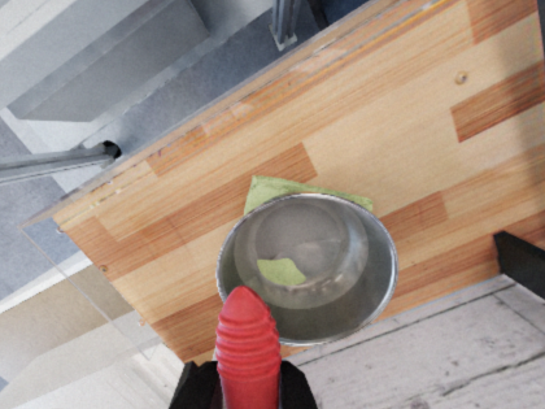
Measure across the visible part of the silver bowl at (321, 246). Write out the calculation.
True size ≈ 12.2 cm
Opposite edges: (241, 218), (378, 315)
Size in pixels = √((378 - 241)² + (315 - 218)²) = 168 px
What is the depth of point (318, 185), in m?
0.183
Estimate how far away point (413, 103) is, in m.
0.163
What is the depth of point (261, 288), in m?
0.193
